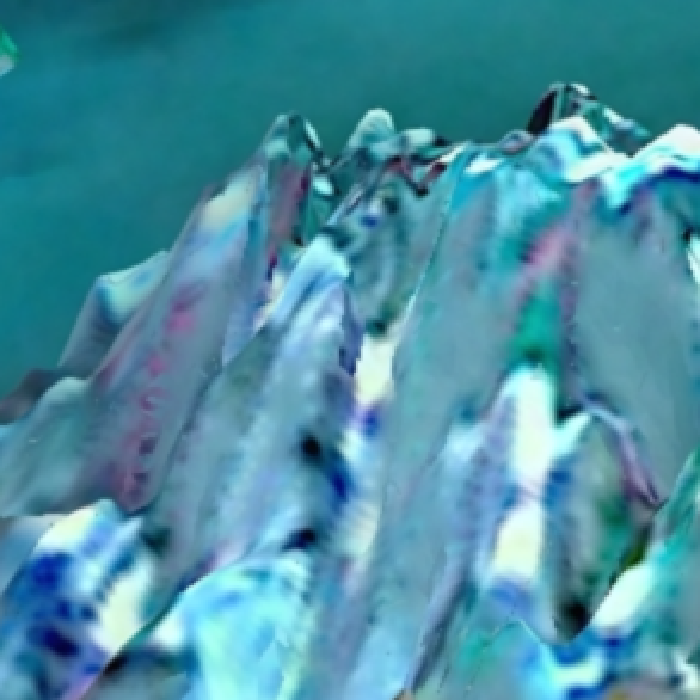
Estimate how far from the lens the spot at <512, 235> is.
39.0 cm

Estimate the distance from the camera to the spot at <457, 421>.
37.6 cm

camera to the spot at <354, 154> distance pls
48.3 cm

